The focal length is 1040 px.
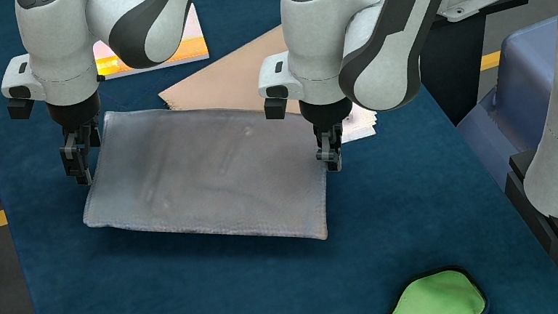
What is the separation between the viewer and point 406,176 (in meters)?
1.585

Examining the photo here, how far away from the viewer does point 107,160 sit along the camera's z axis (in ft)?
5.138

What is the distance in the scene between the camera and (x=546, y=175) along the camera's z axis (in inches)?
57.98

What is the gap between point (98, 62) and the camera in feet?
5.869

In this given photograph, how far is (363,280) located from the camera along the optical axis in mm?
1461

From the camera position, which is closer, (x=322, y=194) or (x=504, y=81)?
(x=322, y=194)

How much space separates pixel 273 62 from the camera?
1.428 metres

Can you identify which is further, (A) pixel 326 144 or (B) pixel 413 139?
(B) pixel 413 139

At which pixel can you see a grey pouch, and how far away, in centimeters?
(245, 168), 153.2 centimeters

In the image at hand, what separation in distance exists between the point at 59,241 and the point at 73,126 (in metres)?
0.191

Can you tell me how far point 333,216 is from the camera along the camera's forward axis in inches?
60.69

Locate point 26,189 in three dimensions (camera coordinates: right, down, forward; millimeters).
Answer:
(-395, 51, 1618)

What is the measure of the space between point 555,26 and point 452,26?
0.590 feet

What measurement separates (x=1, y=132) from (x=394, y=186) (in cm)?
65.3

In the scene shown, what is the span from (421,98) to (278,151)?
0.289 meters

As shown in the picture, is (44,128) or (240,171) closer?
(240,171)

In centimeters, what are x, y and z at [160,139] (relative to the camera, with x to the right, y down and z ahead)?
(-18.1, -2.7, 157.4)

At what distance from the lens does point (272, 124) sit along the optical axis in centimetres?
159.0
